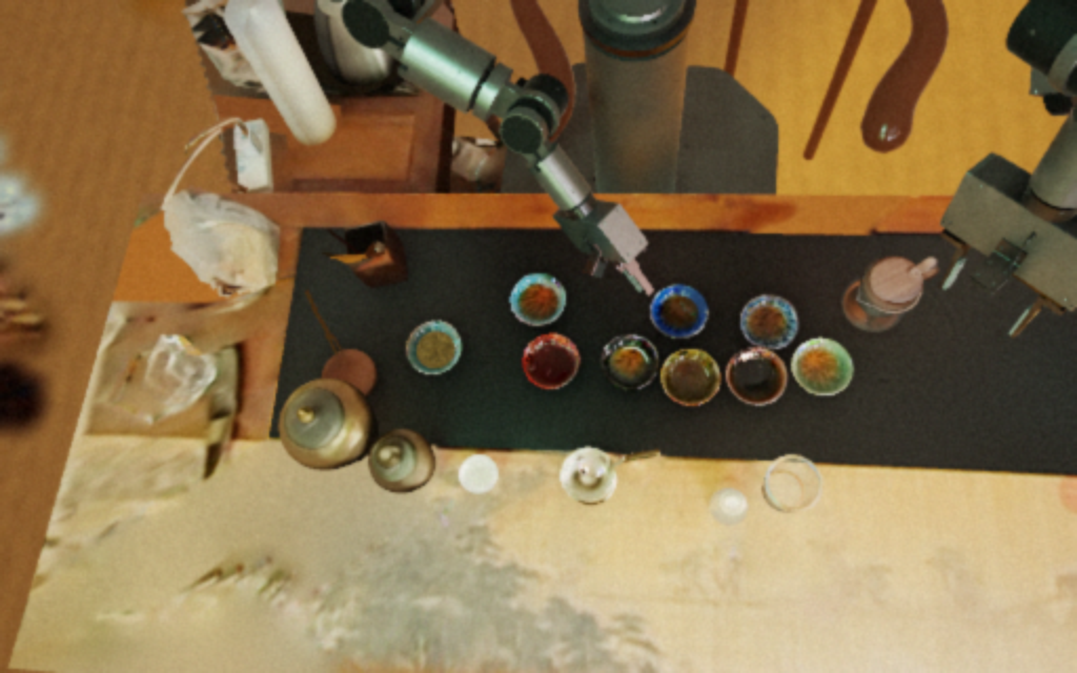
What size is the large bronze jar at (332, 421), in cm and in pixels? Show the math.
Physical size ≈ 12.9 cm
Edges: (281, 439), (371, 409)
Apparent size = √((371 − 281)² + (439 − 409)²) = 95 px
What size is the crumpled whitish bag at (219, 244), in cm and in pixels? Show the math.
Physical size ≈ 18.7 cm
Edges: (164, 225), (277, 265)
Apparent size = √((277 − 164)² + (265 − 225)²) = 120 px
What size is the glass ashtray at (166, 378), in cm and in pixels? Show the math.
Physical size ≈ 9.8 cm
Edges: (151, 396), (195, 348)
Apparent size = √((195 − 151)² + (396 − 348)²) = 65 px
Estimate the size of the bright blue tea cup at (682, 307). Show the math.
Physical size ≈ 8.0 cm
Edges: (660, 330), (698, 292)
Apparent size = √((698 − 660)² + (330 − 292)²) = 54 px
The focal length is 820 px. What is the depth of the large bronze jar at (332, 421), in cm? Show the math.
Distance from the camera = focal length × physical size ÷ apparent size = 820 × 12.9 ÷ 95 = 111.3 cm
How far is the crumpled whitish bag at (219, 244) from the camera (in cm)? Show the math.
Distance from the camera = focal length × physical size ÷ apparent size = 820 × 18.7 ÷ 120 = 127.8 cm
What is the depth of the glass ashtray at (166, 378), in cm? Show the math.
Distance from the camera = focal length × physical size ÷ apparent size = 820 × 9.8 ÷ 65 = 123.6 cm
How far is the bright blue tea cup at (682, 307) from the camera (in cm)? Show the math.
Distance from the camera = focal length × physical size ÷ apparent size = 820 × 8.0 ÷ 54 = 121.5 cm
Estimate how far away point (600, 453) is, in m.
1.16
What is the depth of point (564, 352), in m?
1.24
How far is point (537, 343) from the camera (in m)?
1.25
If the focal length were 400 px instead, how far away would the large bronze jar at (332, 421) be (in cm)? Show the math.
Distance from the camera = focal length × physical size ÷ apparent size = 400 × 12.9 ÷ 95 = 54.3 cm
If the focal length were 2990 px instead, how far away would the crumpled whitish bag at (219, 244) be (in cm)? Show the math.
Distance from the camera = focal length × physical size ÷ apparent size = 2990 × 18.7 ÷ 120 = 465.9 cm
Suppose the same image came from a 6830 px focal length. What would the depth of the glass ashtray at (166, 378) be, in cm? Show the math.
Distance from the camera = focal length × physical size ÷ apparent size = 6830 × 9.8 ÷ 65 = 1029.8 cm
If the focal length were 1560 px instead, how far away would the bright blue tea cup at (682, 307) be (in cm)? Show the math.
Distance from the camera = focal length × physical size ÷ apparent size = 1560 × 8.0 ÷ 54 = 231.1 cm
